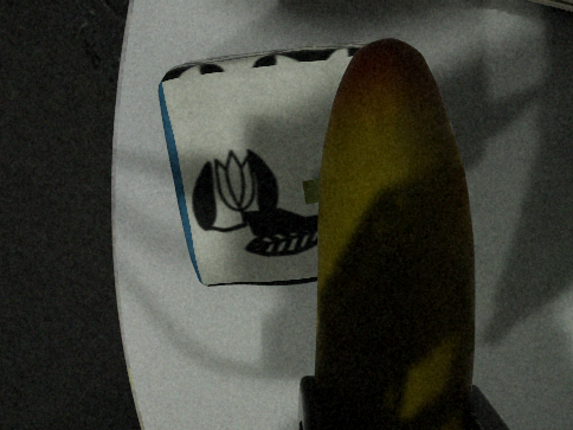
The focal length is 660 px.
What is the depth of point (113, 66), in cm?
101.3
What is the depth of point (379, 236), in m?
0.141
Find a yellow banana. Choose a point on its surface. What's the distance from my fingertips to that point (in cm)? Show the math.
Where the fingertips would meet: at (384, 410), depth: about 16.9 cm
Yellow banana: at (366, 223), depth: about 14.3 cm
Forward = object depth - fingertip depth = 14.3 - 16.9 = -2.6 cm
Right of the fingertips: about -0.8 cm
Down from the fingertips: about -4.6 cm
Straight-line distance = sqrt(forward^2 + right^2 + down^2) = sqrt((-2.6)^2 + (-0.8)^2 + (-4.6)^2) = 5.3 cm
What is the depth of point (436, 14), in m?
0.286
